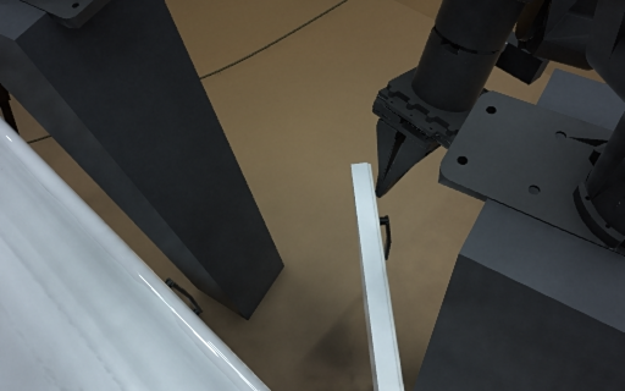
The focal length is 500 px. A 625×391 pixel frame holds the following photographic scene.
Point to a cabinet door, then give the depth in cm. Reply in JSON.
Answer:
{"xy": [374, 287], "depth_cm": 40.1}

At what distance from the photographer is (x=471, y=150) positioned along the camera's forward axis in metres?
0.279

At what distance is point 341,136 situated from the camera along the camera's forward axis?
1250 millimetres

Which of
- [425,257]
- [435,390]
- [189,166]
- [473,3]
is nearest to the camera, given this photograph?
[473,3]

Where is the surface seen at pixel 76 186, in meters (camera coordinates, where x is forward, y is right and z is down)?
(1.270, -0.604, -0.023)

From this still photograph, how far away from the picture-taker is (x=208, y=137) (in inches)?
25.47

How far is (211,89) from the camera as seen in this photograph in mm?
1380

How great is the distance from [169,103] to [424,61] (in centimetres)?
29.6

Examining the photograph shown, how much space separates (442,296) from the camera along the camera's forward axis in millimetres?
1020

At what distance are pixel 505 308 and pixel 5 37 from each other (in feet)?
1.337

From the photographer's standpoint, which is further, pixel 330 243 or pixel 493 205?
pixel 330 243

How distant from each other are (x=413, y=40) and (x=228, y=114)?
550 mm

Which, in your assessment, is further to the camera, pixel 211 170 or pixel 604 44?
pixel 211 170

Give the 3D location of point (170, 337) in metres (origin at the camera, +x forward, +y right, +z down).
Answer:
(0.267, -0.077, 0.077)

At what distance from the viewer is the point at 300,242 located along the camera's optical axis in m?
1.118

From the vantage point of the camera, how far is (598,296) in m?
0.233

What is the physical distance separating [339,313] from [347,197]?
275 mm

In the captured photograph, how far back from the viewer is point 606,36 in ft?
0.550
